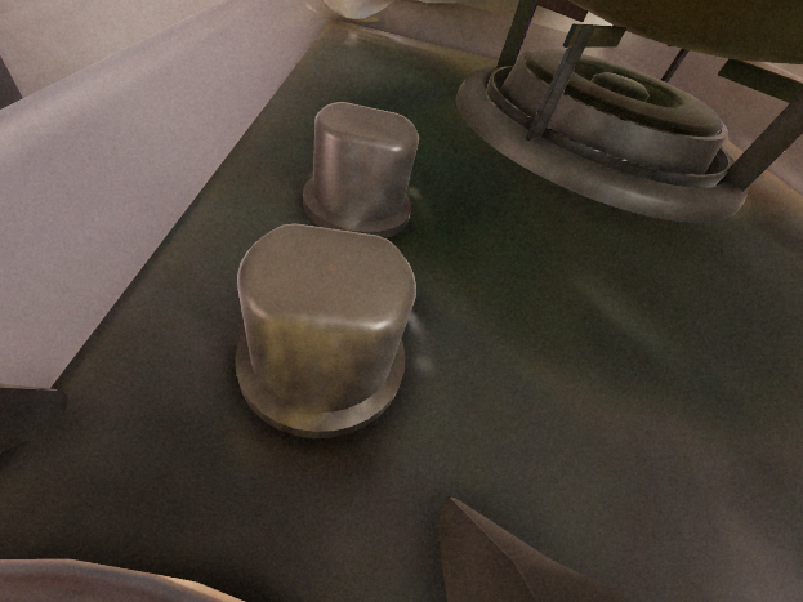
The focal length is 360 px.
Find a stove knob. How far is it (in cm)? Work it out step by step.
Position in the image: (357, 145)
Opposite edges: (313, 161), (409, 177)
Size in the image = sqrt((409 - 313)^2 + (177 - 161)^2) = 97 px
Physical size ≈ 3.7 cm
Distance from the camera = focal length * physical size / size in the image = 360 * 3.7 / 97 = 13.7 cm
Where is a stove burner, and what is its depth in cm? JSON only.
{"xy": [610, 93], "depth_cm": 23.0}
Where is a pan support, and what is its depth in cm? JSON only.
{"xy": [761, 80], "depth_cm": 21.3}
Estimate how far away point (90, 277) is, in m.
0.122
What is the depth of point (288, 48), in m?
0.314
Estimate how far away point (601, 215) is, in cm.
20.3
